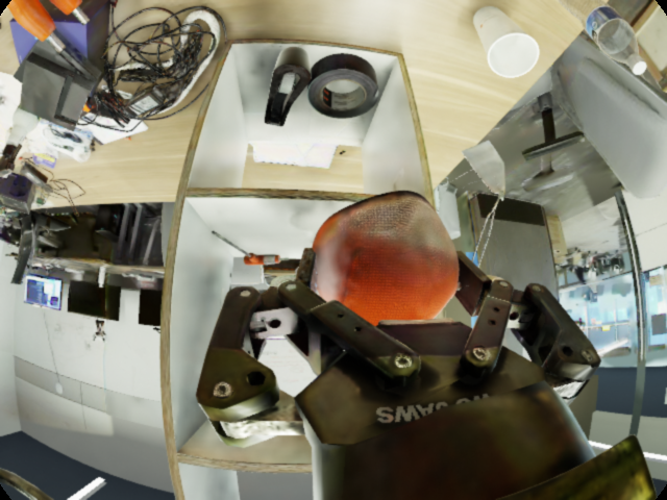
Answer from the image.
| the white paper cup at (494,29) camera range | 264 mm |
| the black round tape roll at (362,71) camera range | 397 mm |
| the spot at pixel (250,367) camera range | 74 mm |
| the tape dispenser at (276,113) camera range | 481 mm |
